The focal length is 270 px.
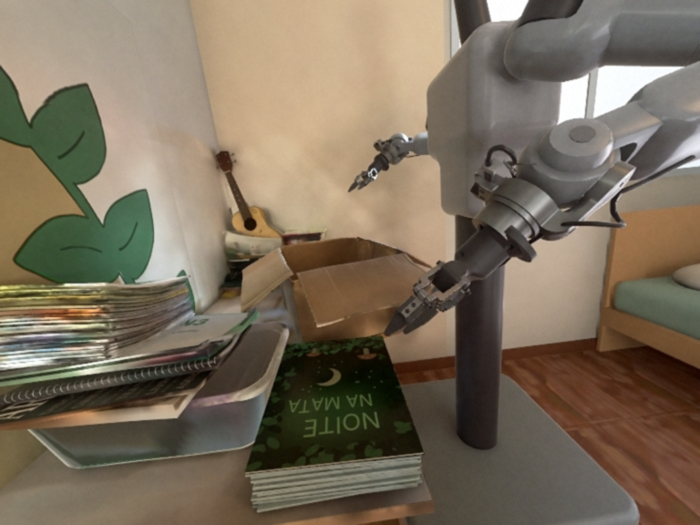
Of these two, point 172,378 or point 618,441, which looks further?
point 618,441

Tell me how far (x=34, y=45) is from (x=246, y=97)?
0.840 meters

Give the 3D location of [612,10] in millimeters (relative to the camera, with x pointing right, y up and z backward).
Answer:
(363, 349, -368)

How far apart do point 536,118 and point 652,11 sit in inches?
7.67

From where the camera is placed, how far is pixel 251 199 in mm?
1341

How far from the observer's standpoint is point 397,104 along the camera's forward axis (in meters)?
1.290

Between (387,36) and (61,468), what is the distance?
5.553 ft

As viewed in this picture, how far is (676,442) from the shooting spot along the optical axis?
1062 mm

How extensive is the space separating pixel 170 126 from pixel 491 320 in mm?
1184

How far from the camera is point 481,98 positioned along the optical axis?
1.744ft

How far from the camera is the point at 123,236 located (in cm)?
64.5

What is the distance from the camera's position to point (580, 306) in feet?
5.294

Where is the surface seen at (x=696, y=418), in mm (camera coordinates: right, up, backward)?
(1503, -678, -1153)

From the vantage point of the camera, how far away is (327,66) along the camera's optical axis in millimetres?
1233

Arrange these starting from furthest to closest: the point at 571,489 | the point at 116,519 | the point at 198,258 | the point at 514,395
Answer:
the point at 514,395, the point at 198,258, the point at 571,489, the point at 116,519

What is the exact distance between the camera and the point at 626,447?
1059mm

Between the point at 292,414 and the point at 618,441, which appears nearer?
the point at 292,414
